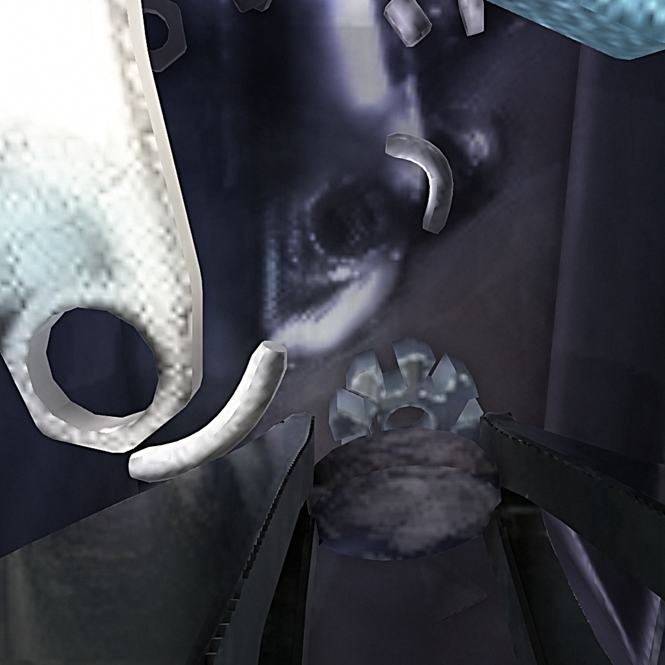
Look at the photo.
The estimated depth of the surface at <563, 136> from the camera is 10.8 centimeters.
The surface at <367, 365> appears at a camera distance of 11.2 centimeters.
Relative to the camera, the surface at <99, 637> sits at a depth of 2.6 centimeters.
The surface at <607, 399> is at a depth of 9.6 centimeters.
